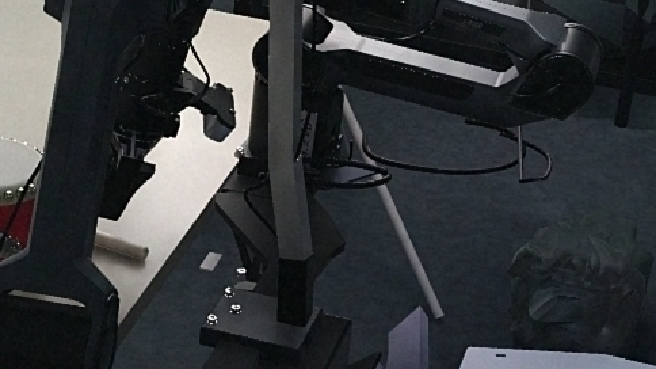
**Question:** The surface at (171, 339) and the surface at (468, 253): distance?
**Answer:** 0.67 m.

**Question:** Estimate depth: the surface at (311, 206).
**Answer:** 1.65 m.

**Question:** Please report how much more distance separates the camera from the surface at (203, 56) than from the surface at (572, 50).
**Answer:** 0.47 m.

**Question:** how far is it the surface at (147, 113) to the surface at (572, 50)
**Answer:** 0.42 m.

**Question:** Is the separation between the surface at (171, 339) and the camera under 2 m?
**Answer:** No.

